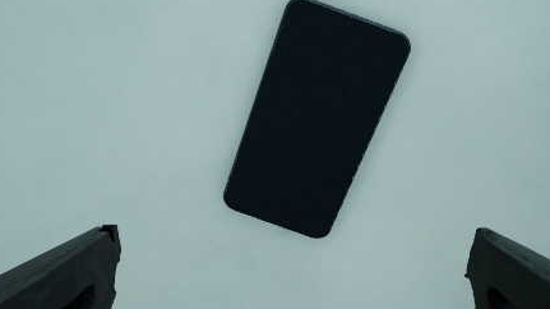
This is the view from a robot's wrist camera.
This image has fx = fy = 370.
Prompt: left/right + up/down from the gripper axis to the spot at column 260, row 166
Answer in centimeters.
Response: Left 2.2 centimeters, down 6.6 centimeters.

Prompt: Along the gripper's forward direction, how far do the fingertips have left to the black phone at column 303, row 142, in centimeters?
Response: 13.8 centimeters.

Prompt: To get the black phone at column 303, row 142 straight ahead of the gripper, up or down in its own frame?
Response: Down.

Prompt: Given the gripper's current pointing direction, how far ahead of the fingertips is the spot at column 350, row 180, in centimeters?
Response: 13.2 centimeters.

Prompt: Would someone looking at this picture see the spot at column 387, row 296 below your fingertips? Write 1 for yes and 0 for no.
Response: 1.

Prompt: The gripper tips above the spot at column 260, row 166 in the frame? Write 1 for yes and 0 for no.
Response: 0.

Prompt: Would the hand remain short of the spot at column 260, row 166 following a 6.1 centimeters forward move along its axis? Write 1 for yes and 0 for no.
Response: 1

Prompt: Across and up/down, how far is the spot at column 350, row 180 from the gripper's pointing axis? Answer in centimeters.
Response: Right 3.7 centimeters, down 7.3 centimeters.

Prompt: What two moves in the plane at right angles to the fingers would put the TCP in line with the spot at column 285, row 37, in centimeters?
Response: Left 0.5 centimeters, up 1.9 centimeters.

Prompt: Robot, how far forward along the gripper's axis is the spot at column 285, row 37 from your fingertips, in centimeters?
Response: 14.8 centimeters.

